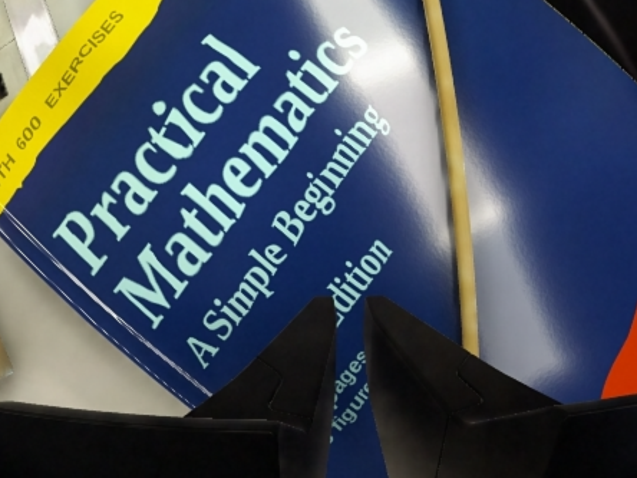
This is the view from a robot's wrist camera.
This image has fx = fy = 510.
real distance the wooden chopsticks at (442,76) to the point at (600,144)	6.0cm
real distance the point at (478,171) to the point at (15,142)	15.1cm
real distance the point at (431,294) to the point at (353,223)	3.2cm
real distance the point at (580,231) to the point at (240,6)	13.2cm
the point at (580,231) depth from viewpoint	15.0cm
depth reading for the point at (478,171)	15.0cm
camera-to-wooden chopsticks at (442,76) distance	14.5cm
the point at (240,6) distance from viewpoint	15.1cm
